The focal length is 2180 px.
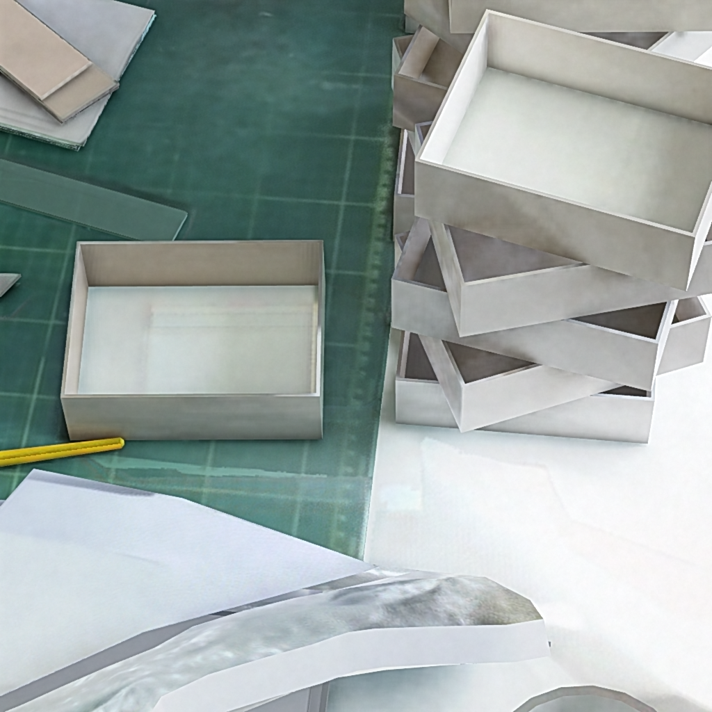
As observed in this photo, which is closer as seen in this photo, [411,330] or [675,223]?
[675,223]

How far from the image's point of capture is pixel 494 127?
3.503 feet

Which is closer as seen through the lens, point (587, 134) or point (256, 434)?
point (587, 134)

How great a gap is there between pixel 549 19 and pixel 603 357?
175mm

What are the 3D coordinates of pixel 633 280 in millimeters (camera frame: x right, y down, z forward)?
(132, -36, 1037)

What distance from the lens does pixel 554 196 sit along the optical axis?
3.256 ft

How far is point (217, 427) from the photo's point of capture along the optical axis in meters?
1.145

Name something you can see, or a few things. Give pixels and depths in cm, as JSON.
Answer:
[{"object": "ruler", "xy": [135, 211], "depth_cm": 124.4}, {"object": "open box", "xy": [221, 368], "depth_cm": 117.9}, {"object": "yellow paintbrush", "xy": [92, 447], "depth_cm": 114.6}]

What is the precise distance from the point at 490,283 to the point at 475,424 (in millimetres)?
114

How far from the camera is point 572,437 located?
115.4 centimetres

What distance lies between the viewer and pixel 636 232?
98.9 cm

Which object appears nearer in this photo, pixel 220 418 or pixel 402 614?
pixel 402 614

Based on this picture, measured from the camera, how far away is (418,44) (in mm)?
1168

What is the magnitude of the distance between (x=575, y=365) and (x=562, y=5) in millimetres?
180

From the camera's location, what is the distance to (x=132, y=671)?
0.960m

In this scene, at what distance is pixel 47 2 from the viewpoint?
1338mm

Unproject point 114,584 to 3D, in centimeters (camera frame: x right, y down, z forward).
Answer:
(-11.3, 10.7, 101.9)

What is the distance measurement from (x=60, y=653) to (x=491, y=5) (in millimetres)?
383
